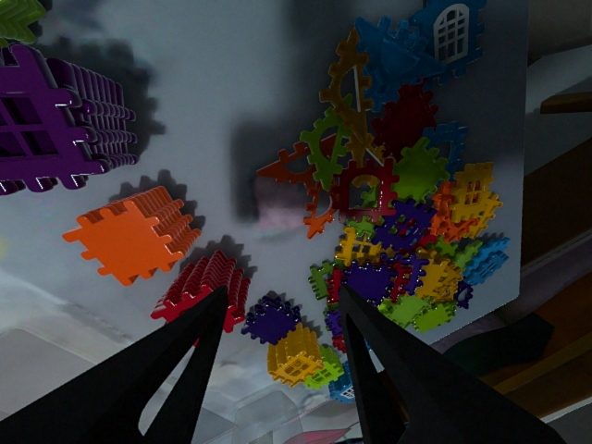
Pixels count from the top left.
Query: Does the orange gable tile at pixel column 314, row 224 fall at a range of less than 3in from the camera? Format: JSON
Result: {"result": false}
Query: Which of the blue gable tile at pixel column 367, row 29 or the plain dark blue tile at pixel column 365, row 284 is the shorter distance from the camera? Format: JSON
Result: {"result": "blue gable tile"}
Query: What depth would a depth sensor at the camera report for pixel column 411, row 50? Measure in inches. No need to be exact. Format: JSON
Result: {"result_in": 5}
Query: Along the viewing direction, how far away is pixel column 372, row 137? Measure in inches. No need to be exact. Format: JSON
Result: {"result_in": 6}
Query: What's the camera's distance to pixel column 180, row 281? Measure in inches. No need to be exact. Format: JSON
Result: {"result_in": 6}
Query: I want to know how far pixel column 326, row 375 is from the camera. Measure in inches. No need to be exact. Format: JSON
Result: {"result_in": 11}
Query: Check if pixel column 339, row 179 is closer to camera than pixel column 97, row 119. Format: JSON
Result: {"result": false}
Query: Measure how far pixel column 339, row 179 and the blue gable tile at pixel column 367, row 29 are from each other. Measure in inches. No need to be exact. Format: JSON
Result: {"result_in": 4}
